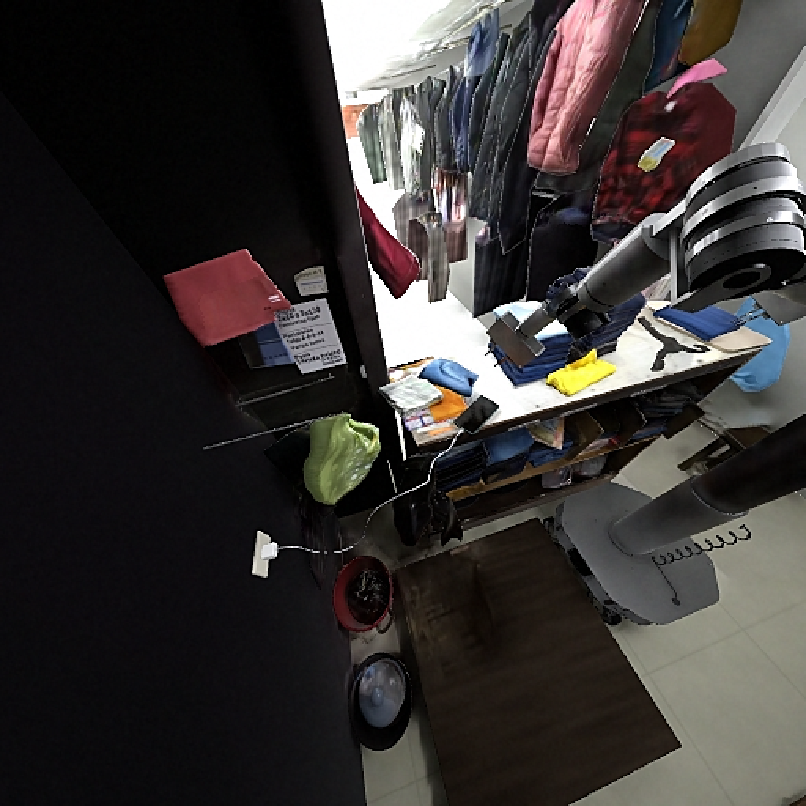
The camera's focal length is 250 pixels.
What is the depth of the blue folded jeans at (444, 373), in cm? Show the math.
Physical size ≈ 18.4 cm
Opposite edges: (426, 366), (473, 384)
Apparent size = √((473 - 426)² + (384 - 366)²) = 50 px
Depth = focal length · physical size / apparent size = 250 · 18.4 / 50 = 92.0 cm
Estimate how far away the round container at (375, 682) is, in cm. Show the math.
Physical size ≈ 19.9 cm
Opposite edges: (358, 692), (404, 692)
Apparent size = 404 - 358 = 46 px
Depth = focal length · physical size / apparent size = 250 · 19.9 / 46 = 108.2 cm
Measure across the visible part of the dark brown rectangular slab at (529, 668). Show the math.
Physical size ≈ 93.5 cm
Opposite edges: (426, 707), (613, 638)
Apparent size = √((613 - 426)² + (707 - 638)²) = 199 px
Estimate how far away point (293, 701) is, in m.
0.737
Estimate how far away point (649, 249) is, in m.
0.356
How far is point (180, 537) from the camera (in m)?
0.504
